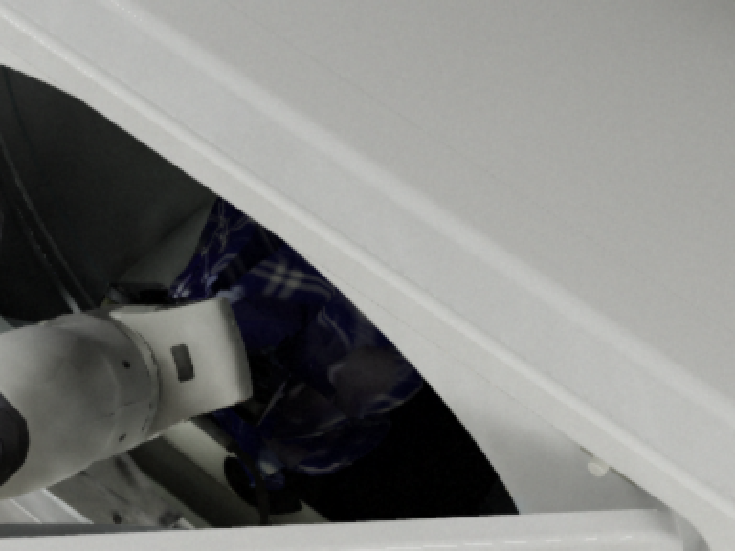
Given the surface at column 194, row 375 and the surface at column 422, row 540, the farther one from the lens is the surface at column 194, row 375.
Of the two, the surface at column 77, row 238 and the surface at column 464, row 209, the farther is the surface at column 77, row 238.
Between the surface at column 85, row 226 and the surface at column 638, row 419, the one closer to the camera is the surface at column 638, row 419.
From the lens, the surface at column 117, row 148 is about 121.0 cm away.
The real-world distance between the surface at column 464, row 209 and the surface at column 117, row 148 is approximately 73.1 cm.
